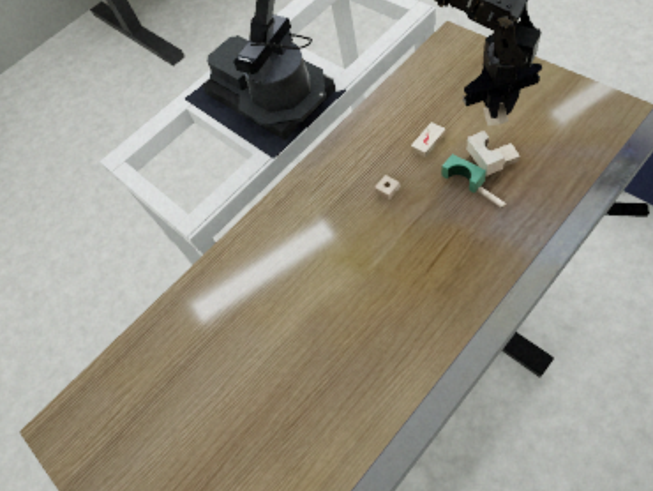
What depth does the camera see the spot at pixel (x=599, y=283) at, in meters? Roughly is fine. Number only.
1.5

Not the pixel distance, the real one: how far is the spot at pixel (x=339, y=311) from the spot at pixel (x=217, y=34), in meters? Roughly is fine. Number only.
1.9

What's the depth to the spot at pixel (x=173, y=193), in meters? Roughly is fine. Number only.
1.9

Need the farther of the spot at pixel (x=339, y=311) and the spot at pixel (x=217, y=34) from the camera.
spot at pixel (x=217, y=34)

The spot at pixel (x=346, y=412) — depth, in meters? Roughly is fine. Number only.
0.7

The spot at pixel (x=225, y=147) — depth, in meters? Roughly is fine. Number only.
2.0

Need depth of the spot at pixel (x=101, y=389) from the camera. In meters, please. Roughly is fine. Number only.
0.8

